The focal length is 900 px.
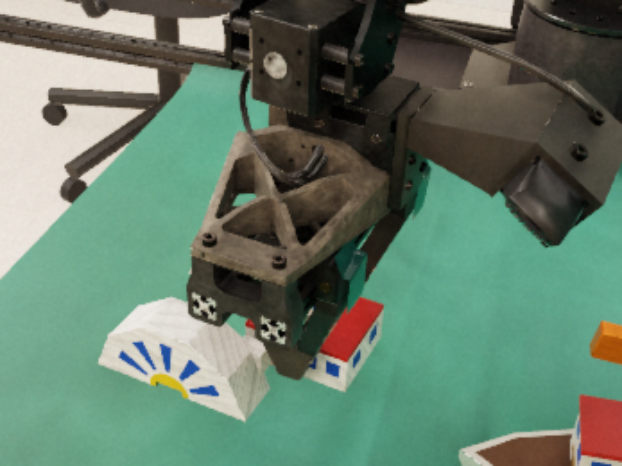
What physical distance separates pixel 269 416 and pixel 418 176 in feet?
0.576

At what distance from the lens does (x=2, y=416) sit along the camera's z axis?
47.6 cm

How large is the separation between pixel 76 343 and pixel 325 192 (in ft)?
0.771

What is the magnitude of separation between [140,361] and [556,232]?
8.66 inches

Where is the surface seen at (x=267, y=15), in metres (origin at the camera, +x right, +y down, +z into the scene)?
(-0.015, -0.077, 0.320)

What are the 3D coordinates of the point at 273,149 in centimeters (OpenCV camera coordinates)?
(-1.5, -3.4, 37.0)

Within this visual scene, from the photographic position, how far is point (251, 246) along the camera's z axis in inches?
13.23

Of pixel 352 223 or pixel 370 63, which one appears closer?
pixel 370 63

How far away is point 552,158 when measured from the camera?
304 mm

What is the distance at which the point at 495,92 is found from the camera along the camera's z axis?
34.4 cm

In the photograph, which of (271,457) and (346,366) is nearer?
(346,366)

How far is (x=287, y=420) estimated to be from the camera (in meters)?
0.480

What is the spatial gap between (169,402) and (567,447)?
0.690 feet

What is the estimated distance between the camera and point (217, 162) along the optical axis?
69.6 cm

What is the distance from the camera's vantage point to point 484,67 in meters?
0.801

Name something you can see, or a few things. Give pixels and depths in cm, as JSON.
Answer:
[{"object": "wheelhouse", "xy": [613, 465], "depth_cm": 36.3}]

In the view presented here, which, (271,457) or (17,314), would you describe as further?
(17,314)

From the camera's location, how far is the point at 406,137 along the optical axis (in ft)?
1.127
